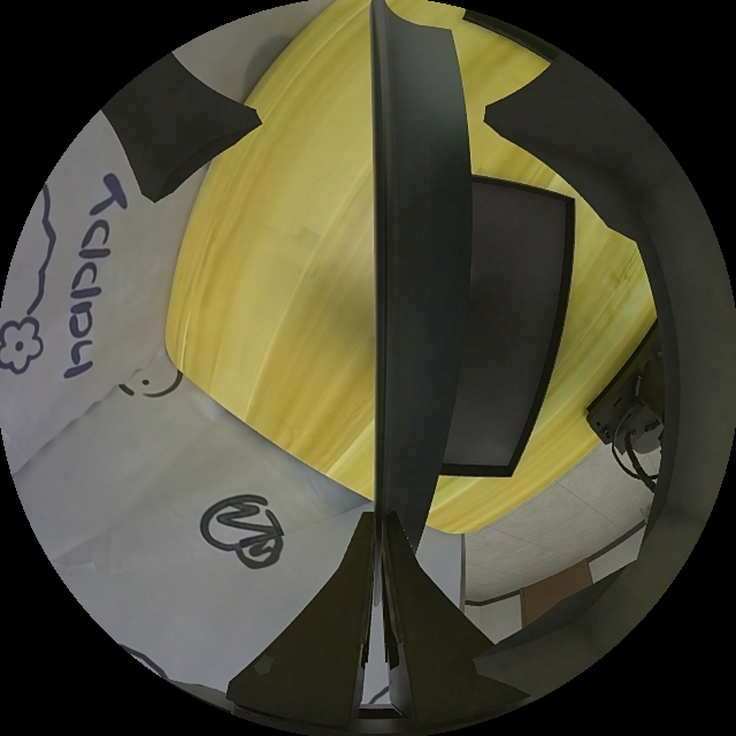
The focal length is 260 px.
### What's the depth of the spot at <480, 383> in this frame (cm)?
About 24.2 centimeters.

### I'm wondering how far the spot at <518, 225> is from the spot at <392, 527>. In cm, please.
They're about 23.5 centimeters apart.

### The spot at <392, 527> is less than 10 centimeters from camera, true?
yes

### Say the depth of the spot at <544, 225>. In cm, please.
16.5 centimeters or so.

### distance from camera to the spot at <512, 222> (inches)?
It's 6.8 inches away.

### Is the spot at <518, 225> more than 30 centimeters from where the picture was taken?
no

